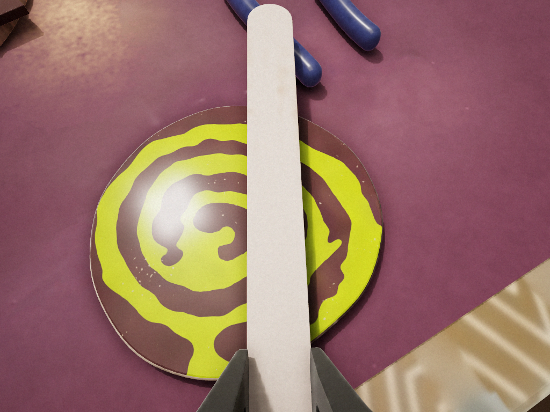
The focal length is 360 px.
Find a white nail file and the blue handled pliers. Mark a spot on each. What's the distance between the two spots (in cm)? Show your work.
White nail file: pixel (281, 214), depth ≈ 12.3 cm
Blue handled pliers: pixel (362, 36), depth ≈ 17.4 cm
Offset across the image ≈ 9.5 cm
Depth offset = 17.4 − 12.3 = 5.1 cm
Straight-line distance = √(offset across the image² + depth offset²) = √(9.5² + 5.1²) = 10.8 cm
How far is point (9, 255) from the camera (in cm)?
14.2
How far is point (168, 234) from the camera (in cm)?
13.7
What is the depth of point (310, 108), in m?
0.17
